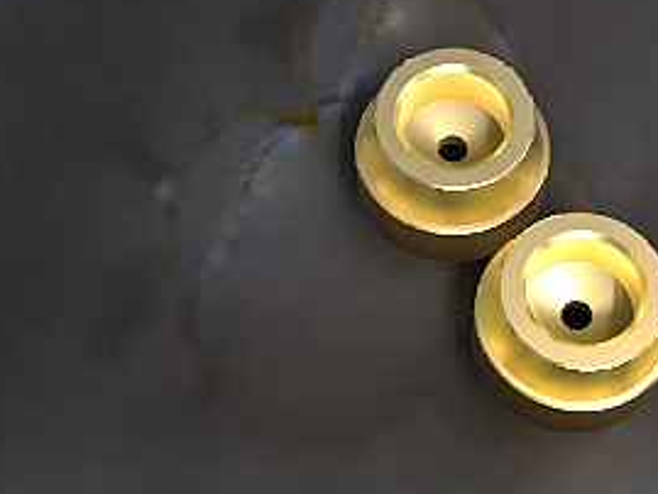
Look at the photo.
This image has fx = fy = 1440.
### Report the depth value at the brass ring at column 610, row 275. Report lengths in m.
0.283 meters

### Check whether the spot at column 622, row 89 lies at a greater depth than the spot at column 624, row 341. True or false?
true

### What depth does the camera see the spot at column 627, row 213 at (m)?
0.304 meters

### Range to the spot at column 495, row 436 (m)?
0.285 meters

